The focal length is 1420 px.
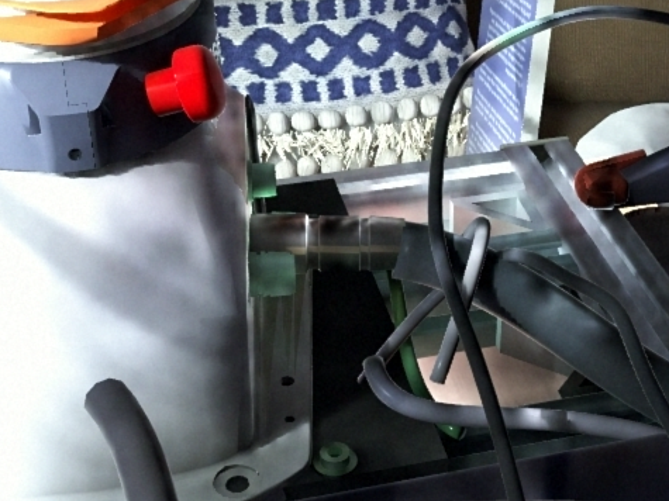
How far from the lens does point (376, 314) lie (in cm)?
59.9

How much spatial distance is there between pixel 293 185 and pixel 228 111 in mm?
118

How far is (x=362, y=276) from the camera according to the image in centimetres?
62.2

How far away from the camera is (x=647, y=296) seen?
2.078 feet

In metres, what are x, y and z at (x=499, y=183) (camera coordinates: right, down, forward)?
(0.081, -0.033, 0.701)

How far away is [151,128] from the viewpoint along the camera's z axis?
51.5 centimetres

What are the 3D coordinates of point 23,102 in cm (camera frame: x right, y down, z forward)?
(-10.6, -5.1, 49.8)

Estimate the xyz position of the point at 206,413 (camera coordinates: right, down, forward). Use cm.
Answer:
(-4.5, 5.7, 50.9)

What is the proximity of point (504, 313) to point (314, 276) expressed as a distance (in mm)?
107

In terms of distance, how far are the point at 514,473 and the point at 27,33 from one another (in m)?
0.222

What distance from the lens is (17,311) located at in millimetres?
495

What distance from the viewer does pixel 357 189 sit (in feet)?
2.342

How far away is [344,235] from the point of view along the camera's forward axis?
548 millimetres

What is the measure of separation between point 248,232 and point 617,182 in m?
0.199

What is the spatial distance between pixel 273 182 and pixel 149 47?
0.288 ft

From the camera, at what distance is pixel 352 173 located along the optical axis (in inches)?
28.04

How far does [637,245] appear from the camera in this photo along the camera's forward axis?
0.652 m

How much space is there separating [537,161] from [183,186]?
0.832 ft
